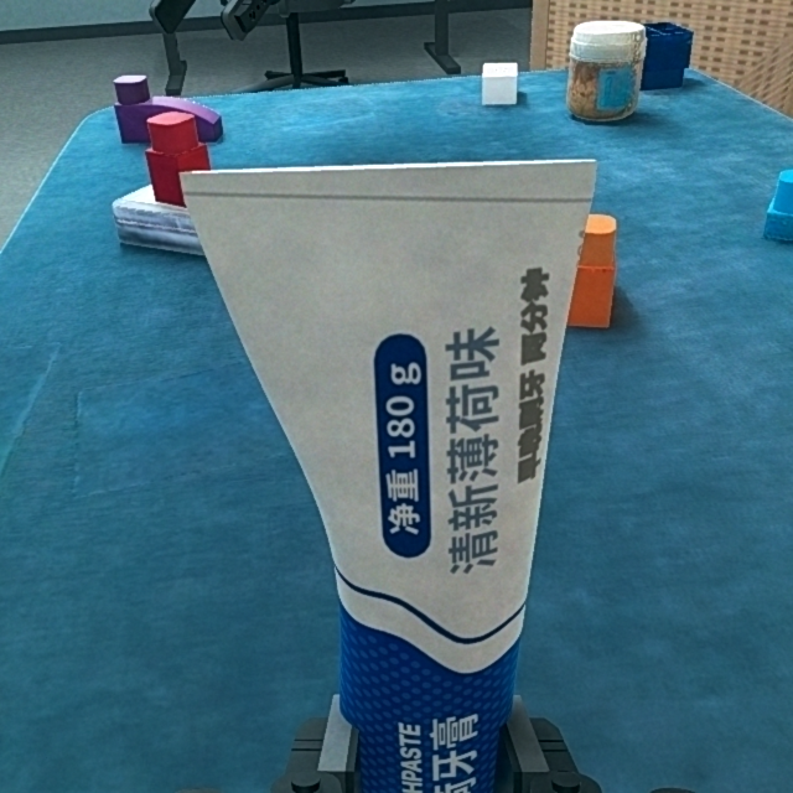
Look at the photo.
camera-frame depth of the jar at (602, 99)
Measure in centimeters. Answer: Roughly 80.9 cm.
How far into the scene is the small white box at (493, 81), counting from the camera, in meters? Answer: About 0.883 m from the camera.
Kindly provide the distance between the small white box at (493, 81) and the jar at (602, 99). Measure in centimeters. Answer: About 13.0 cm.
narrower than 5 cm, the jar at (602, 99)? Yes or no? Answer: No
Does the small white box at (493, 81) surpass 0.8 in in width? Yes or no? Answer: Yes
